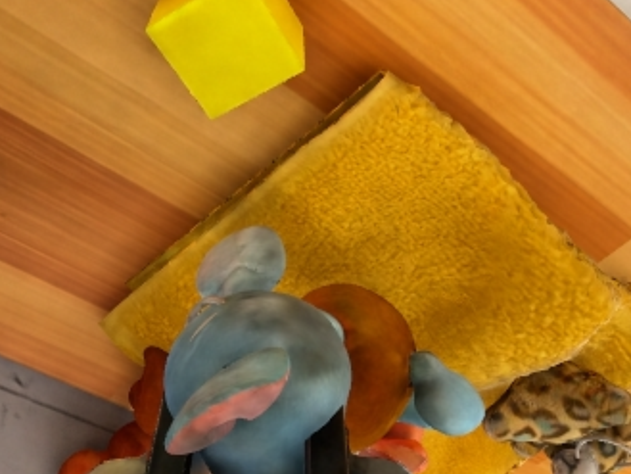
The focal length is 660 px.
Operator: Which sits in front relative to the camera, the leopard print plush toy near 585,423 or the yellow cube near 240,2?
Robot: The yellow cube, I think.
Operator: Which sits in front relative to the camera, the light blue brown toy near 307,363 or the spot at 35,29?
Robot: The light blue brown toy near 307,363, I think.
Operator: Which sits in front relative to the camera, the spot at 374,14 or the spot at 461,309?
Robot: The spot at 374,14, I think.
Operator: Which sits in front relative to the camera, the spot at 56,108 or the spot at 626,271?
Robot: The spot at 56,108, I think.
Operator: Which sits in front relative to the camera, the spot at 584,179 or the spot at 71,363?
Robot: The spot at 584,179, I think.
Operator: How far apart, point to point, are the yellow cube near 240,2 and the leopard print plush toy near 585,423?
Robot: approx 0.183 meters
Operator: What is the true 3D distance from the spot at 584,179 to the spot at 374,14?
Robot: It comes to 0.095 meters.
